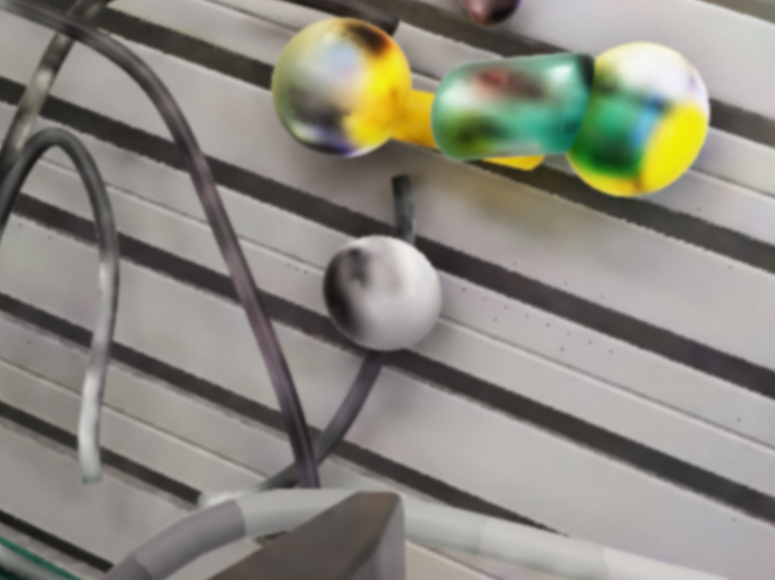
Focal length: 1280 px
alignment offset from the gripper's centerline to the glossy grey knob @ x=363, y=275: 0.06 metres to the left, 0.04 metres down
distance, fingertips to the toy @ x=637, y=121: 0.20 metres
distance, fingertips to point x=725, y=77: 0.24 metres
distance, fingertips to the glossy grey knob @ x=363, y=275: 0.22 metres
